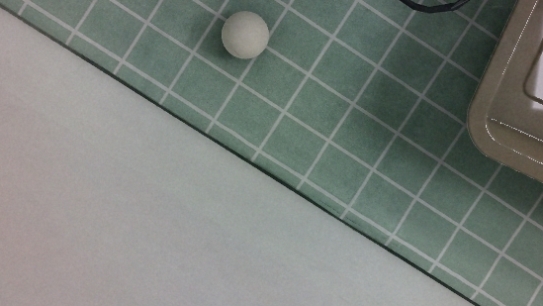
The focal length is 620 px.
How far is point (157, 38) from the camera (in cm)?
54.1
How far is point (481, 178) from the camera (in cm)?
56.1
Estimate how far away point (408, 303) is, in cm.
41.1
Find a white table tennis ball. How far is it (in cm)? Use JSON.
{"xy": [245, 34], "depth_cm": 50.4}
